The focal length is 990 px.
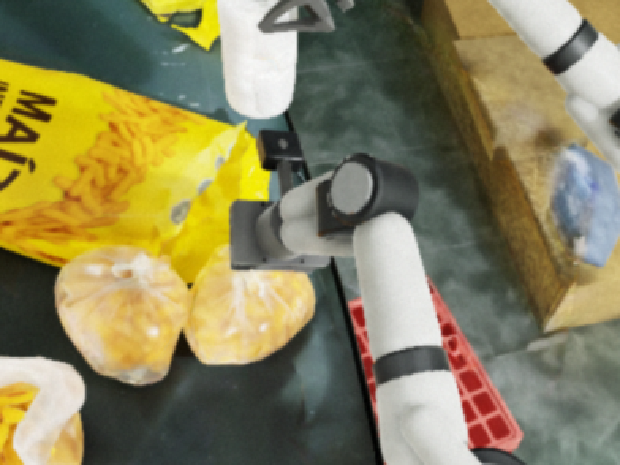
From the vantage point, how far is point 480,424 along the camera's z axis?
1.85 meters

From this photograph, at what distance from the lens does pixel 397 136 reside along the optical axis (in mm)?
2800

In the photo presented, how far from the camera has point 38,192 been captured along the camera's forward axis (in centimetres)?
120.7

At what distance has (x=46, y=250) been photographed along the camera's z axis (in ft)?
4.09

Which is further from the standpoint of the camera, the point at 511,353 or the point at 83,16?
the point at 511,353

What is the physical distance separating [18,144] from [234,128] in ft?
0.85

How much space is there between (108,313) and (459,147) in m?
1.83

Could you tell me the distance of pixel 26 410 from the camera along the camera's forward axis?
3.496ft

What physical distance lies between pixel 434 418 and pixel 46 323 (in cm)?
61.9

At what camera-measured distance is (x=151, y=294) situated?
112.6 centimetres

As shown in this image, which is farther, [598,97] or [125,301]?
[125,301]

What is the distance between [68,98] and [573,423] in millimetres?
1522

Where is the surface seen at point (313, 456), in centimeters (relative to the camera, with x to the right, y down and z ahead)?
(0.5, 25.7, 114.3)

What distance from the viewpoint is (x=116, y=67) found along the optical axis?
4.822 feet

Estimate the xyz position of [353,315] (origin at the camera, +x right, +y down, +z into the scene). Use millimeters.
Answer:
(87, 165, 1967)

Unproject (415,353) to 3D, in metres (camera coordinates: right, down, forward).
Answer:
(0.085, 0.098, 0.793)

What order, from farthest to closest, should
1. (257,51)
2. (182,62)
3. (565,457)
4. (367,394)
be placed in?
(565,457) > (182,62) > (367,394) > (257,51)

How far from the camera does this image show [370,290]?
0.83 metres

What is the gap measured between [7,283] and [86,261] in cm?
15.8

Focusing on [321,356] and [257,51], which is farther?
[321,356]

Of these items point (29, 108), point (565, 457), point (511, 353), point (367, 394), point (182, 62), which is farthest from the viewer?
point (511, 353)

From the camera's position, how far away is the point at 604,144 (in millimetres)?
1001

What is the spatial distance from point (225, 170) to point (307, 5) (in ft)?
1.11
